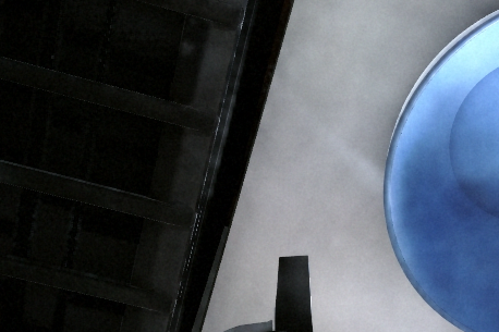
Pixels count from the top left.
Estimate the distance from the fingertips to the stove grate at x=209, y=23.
0.183 m, roughly.
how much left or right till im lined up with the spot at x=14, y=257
It's 0.175 m to the left.
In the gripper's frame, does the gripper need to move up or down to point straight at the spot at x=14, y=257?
Shift down.
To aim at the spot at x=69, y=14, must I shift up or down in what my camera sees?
Camera frame says up.
